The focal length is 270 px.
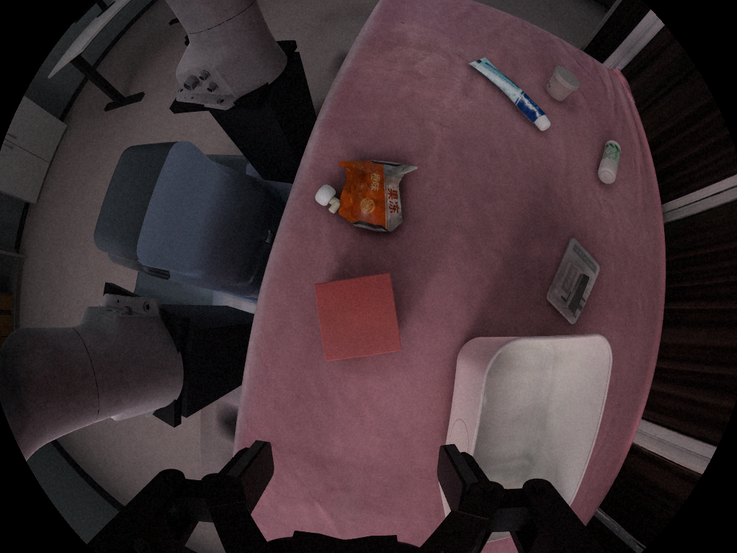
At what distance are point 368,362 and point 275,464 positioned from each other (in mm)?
200

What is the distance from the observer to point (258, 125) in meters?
0.414

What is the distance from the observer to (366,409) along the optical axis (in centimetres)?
29.6

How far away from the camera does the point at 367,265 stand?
12.38 inches

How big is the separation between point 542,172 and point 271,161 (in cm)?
55.8

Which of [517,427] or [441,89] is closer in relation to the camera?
[517,427]

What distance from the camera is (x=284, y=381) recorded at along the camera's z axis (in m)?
0.300

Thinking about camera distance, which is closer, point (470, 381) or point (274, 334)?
point (470, 381)

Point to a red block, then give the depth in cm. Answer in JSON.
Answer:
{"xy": [356, 309], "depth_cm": 24.3}

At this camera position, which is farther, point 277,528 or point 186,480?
point 277,528

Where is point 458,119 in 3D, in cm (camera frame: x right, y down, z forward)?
(13.5, -23.5, 33.8)

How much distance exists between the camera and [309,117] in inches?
20.75

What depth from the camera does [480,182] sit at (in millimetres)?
327

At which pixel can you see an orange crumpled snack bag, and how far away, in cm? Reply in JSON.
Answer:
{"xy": [359, 205], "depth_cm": 29.4}

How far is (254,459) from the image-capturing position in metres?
0.091

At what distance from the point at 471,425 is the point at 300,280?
0.242m

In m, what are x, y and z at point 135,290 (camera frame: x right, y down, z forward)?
(-0.780, 0.048, 0.656)

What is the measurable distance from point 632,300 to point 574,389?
248 mm

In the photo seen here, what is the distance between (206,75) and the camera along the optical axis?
0.269 meters
